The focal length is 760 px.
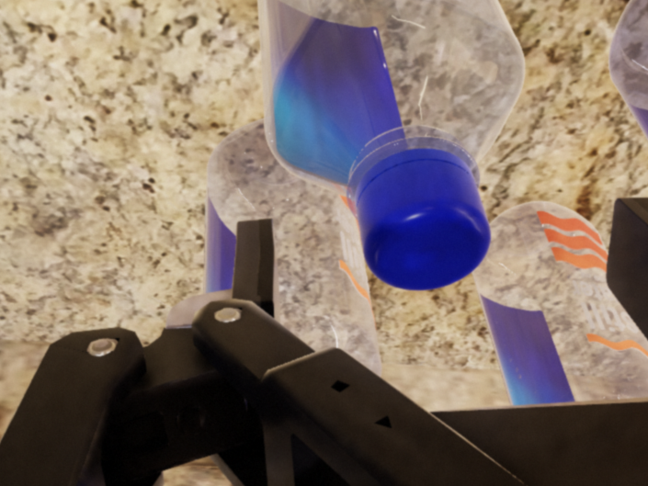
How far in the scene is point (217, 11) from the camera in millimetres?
319

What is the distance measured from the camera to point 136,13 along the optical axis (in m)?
0.317

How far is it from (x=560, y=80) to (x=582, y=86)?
1.3 cm

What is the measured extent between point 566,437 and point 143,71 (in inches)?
11.23

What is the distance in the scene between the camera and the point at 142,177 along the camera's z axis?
1.260 ft

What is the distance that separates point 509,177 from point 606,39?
89 millimetres

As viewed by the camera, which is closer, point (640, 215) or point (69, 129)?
point (640, 215)

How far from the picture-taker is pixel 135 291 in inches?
17.69

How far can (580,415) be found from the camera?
0.327 feet

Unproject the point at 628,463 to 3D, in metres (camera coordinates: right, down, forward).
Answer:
(0.036, 0.026, 0.091)

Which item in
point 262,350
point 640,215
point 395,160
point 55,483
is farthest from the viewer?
point 395,160

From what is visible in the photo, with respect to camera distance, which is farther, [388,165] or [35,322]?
[35,322]

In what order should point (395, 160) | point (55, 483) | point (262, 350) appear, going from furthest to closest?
point (395, 160) → point (262, 350) → point (55, 483)

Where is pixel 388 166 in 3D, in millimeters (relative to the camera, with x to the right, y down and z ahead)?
(15, -17, 172)

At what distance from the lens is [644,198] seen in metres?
0.159

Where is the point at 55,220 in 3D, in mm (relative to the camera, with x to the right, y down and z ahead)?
(-143, -12, 401)

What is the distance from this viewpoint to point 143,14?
0.317m

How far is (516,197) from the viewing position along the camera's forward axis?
1.374 feet

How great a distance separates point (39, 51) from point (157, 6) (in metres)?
0.057

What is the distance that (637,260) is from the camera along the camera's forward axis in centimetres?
15.4

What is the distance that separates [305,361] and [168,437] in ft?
0.100

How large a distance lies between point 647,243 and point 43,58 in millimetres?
271
